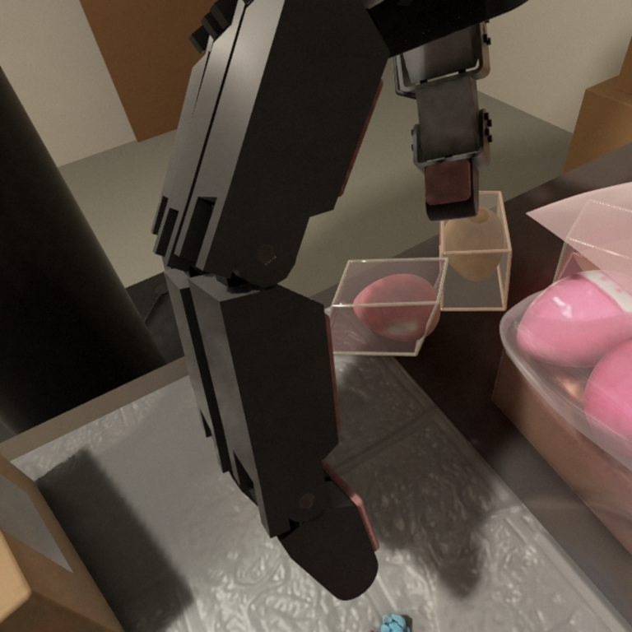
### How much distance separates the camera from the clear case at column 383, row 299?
About 288 millimeters.

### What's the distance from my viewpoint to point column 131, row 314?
About 487 millimeters.

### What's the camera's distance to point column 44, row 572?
About 186 millimeters.

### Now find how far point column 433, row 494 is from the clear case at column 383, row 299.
About 109 millimeters.

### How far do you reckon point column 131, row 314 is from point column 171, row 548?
About 288 millimeters.

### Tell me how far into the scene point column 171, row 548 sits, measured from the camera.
About 249 millimeters.

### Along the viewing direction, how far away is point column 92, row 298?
About 422 millimeters.

